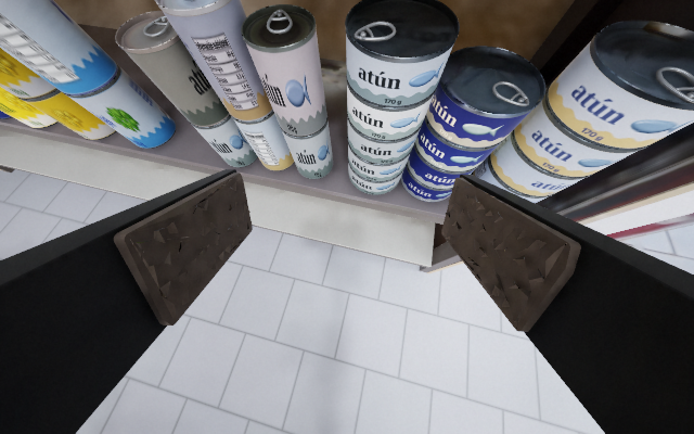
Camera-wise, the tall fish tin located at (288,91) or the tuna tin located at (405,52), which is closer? tuna tin
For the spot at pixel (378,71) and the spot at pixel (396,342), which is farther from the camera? spot at pixel (396,342)
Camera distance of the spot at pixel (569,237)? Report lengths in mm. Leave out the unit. 39
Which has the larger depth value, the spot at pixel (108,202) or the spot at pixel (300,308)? spot at pixel (108,202)
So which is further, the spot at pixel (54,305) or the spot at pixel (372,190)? spot at pixel (372,190)
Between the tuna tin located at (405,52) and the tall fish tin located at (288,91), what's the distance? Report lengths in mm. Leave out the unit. 103
